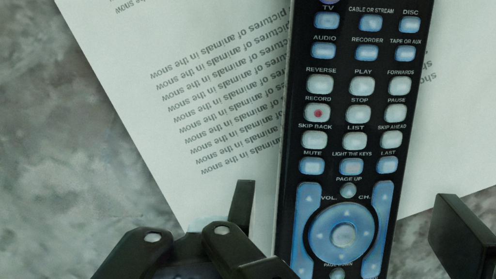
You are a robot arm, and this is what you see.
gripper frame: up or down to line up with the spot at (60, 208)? The gripper should go down.
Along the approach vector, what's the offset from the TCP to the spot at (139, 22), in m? About 0.012 m, forward only.
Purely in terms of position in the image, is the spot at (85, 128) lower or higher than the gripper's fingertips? The spot at (85, 128) is higher in the image.
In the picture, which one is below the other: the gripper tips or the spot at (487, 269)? In the picture, the spot at (487, 269) is below the gripper tips.
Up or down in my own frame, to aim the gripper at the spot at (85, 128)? Shift up.
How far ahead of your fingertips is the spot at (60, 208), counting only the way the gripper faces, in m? 0.014 m ahead.
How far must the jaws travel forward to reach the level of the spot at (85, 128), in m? Looks like 0.015 m.
